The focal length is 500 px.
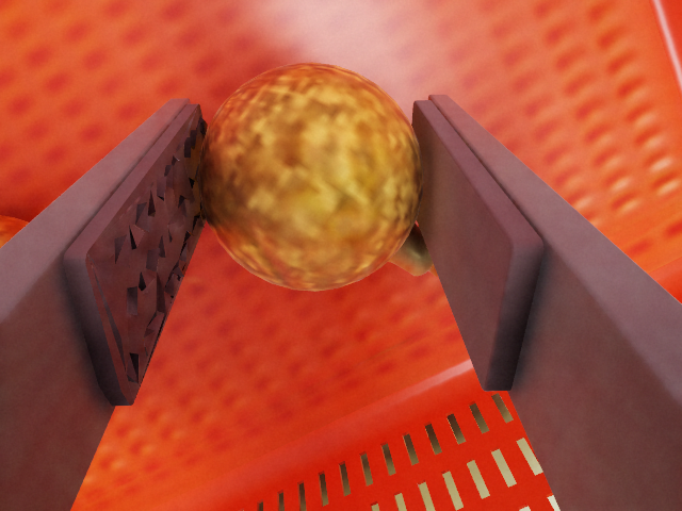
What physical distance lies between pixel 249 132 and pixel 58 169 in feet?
0.306

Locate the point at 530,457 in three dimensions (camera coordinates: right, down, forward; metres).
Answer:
(0.066, 0.071, 0.176)

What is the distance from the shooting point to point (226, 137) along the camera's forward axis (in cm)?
7.4

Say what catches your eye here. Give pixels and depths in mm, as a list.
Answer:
- mottled gold ornament (272,166): 70 mm

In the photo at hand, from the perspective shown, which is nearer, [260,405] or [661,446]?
[661,446]

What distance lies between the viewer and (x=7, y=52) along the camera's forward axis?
0.424ft

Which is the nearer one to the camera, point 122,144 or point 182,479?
point 122,144

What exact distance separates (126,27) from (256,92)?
0.249 ft

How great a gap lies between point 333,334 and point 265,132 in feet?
0.313

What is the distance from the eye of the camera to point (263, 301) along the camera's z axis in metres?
0.152

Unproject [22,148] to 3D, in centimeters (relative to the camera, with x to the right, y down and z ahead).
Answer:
(-8.6, -2.9, 13.7)

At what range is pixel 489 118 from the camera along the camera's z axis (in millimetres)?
138

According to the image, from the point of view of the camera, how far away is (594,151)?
14.2 centimetres

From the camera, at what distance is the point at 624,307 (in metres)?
0.037

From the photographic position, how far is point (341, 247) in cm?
7.5

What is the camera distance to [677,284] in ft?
0.500

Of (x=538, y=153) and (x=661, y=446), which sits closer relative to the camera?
(x=661, y=446)

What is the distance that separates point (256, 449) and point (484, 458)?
74 millimetres
